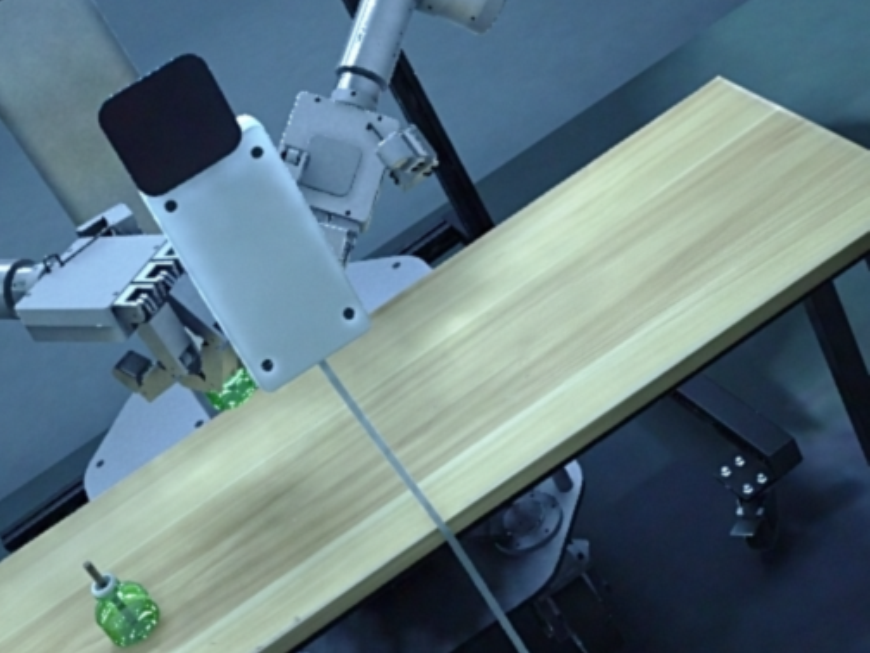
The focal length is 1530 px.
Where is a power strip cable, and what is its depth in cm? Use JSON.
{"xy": [334, 377], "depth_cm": 107.7}
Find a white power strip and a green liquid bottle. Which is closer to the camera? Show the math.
White power strip: at (283, 323), depth: about 104.0 cm
Green liquid bottle: at (126, 615), depth: about 120.2 cm
Depths: 104.0 < 120.2
Closer to the camera: white power strip
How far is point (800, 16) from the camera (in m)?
2.787
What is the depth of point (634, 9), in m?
3.097
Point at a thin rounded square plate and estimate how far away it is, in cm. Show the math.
Pixel: (171, 137)
Endpoints: (118, 157), (222, 94)
Span in the image = sqrt((222 - 118)^2 + (157 - 94)^2) = 122 px
Real span: about 7.6 cm
Depth = focal length * real span / span in the image = 1530 * 7.6 / 122 = 95.3 cm
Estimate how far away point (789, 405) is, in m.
2.053
